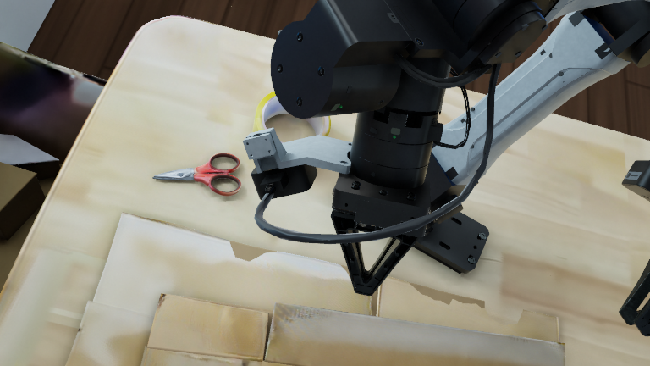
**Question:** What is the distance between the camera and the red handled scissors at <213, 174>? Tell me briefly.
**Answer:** 780mm, roughly.

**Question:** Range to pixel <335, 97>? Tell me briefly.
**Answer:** Approximately 358mm.

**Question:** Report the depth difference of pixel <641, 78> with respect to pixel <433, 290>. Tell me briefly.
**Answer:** Estimated 1332mm.

